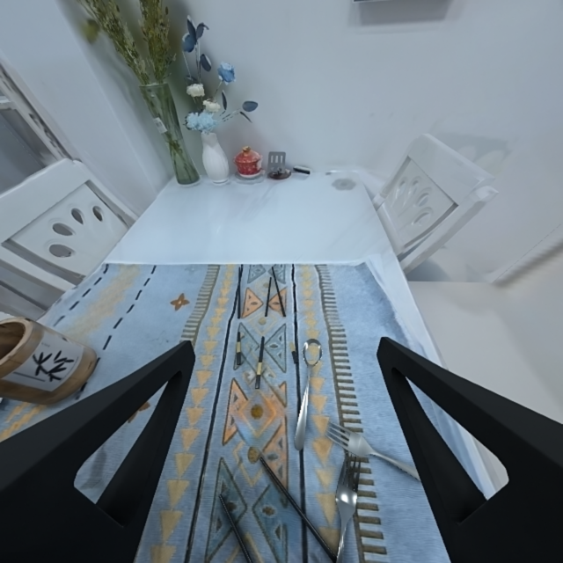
**Give me the side offset to the silver spoon at (297, 436), measured from the fingertips. Answer in cm. Number only. Count left as positive.**
-2.1

**Hand frame: the silver spoon at (297, 436)'s up/down offset from the tool axis in cm? Number only. Use signs: + is up.**
-24.5

**By how much should the gripper move forward to bring its tips level with the black chopstick at (282, 488) in cm? Number only.**
2.3

